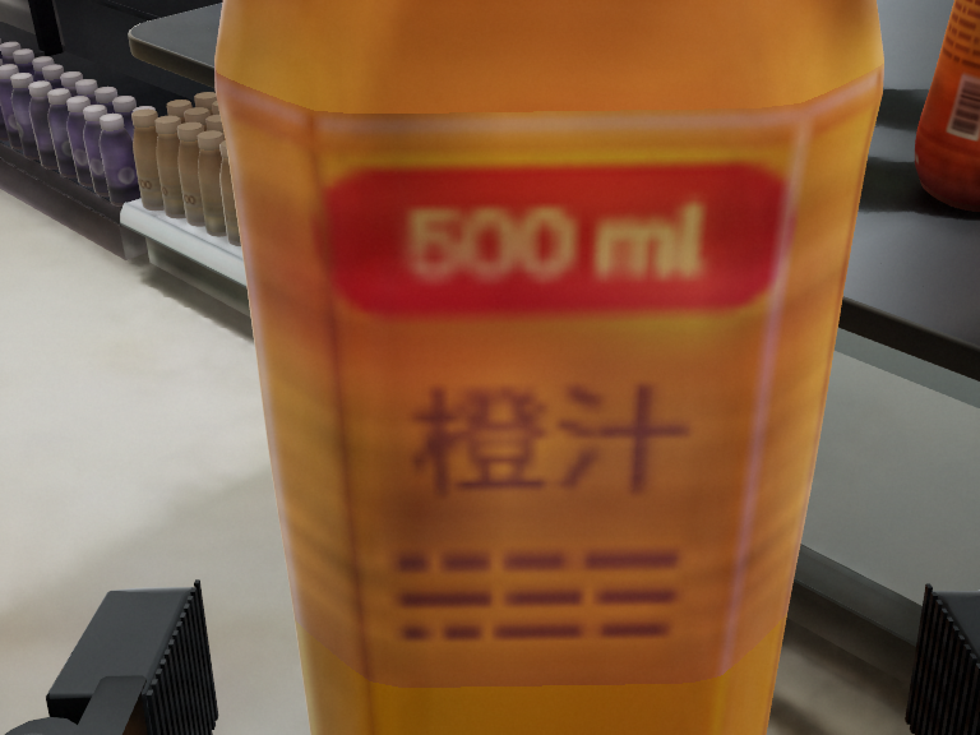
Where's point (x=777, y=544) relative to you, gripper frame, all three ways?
25 millimetres to the right; 4 millimetres up; 11 millimetres forward

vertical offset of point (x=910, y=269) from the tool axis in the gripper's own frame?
72 millimetres down

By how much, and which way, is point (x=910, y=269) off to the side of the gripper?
165 millimetres to the right

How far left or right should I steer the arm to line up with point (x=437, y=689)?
13 millimetres to the left

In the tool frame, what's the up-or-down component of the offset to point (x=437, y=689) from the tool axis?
13 millimetres down

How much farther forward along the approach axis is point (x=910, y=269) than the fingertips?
346 millimetres

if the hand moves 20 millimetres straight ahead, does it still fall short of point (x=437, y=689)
no

